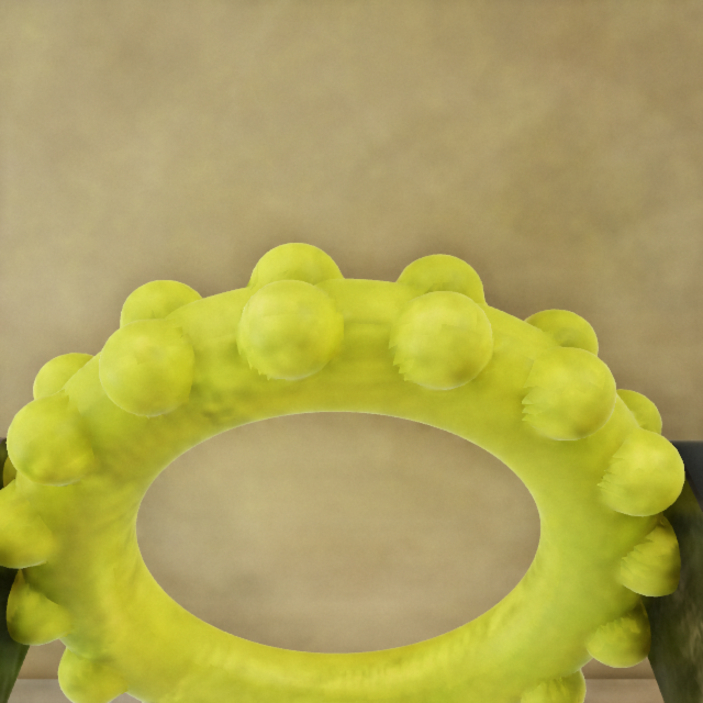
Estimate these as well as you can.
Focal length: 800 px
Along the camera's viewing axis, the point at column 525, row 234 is 9 cm out.
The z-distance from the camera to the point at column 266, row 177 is 9 cm.
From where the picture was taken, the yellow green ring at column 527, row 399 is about 6 cm away.
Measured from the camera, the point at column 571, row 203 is 9 cm away.
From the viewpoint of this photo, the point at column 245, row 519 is 12 cm away.
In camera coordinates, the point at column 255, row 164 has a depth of 9 cm.
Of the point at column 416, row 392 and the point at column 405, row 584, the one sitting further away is the point at column 405, row 584.
